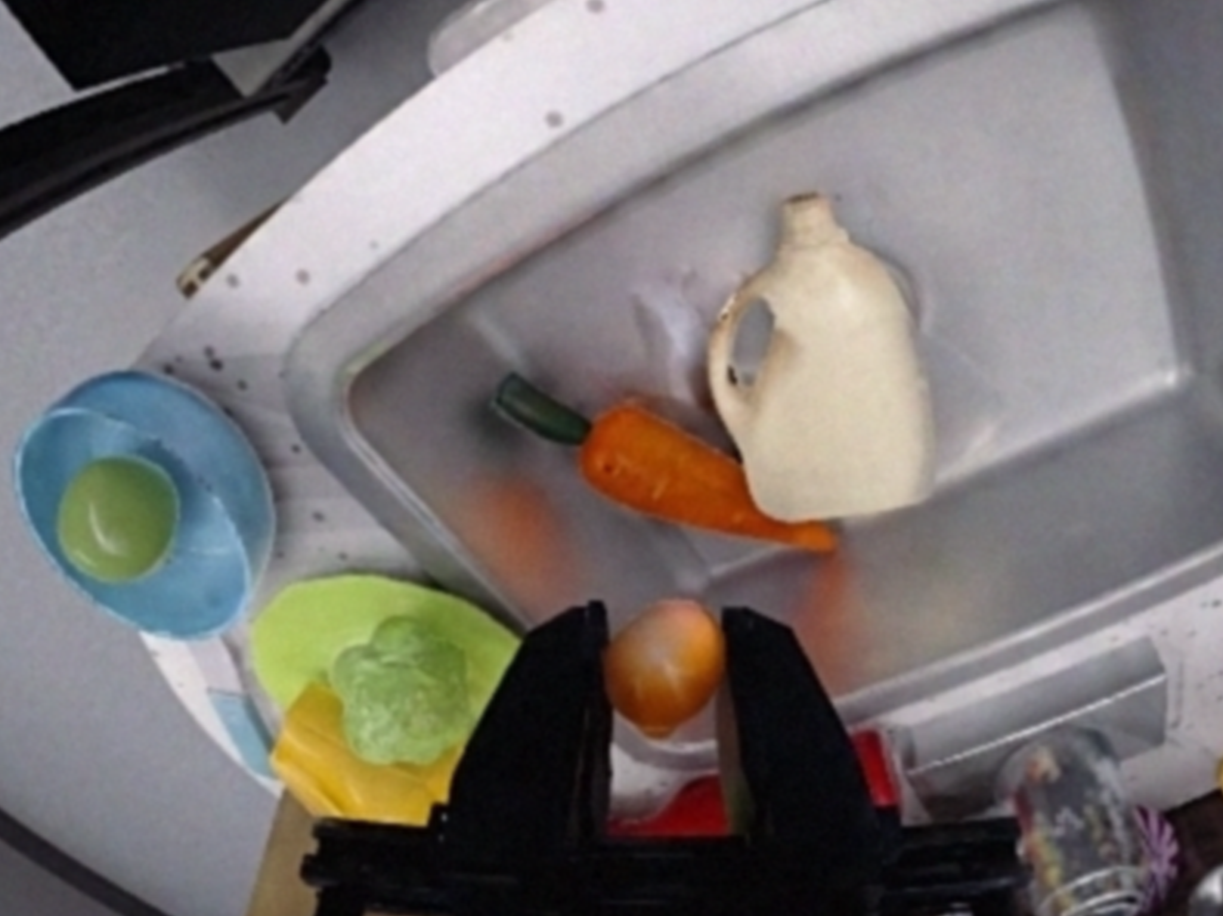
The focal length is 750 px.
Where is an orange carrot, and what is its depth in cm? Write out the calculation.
Location: (701, 481)
Edge pixels: (641, 513), (683, 430)
Size in pixels = sqrt((683 - 641)**2 + (513 - 430)**2) = 93 px
Real size ~ 2.8 cm
Depth = focal length * real size / size in pixels = 750 * 2.8 / 93 = 22.6 cm
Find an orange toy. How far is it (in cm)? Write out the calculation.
Location: (676, 676)
Edge pixels: (619, 711), (715, 616)
Size in pixels = sqrt((715 - 619)**2 + (711 - 616)**2) = 135 px
Real size ~ 2.0 cm
Depth = focal length * real size / size in pixels = 750 * 2.0 / 135 = 11.1 cm
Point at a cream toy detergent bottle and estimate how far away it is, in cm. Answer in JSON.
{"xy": [849, 366], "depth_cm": 18.8}
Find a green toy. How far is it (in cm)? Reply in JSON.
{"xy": [116, 512], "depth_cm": 14.2}
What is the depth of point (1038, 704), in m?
0.218
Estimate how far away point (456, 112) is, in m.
0.117
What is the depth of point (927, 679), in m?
0.217
